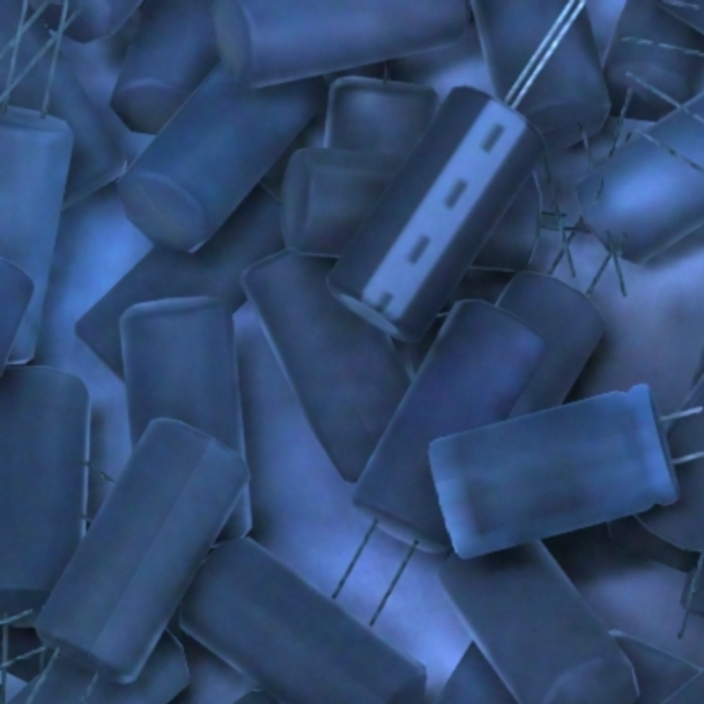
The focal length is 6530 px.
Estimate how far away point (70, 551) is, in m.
0.717
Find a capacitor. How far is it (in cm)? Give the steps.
Position in the image: (462, 213)
Edges: (426, 128), (520, 190)
Size in the image = √((520 - 426)² + (190 - 128)²) = 113 px
Actual size ≈ 1.2 cm
Distance from the camera = focal length × actual size / size in the image = 6530 × 1.2 / 113 = 69.3 cm
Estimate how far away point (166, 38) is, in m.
0.740
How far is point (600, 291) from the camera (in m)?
0.734
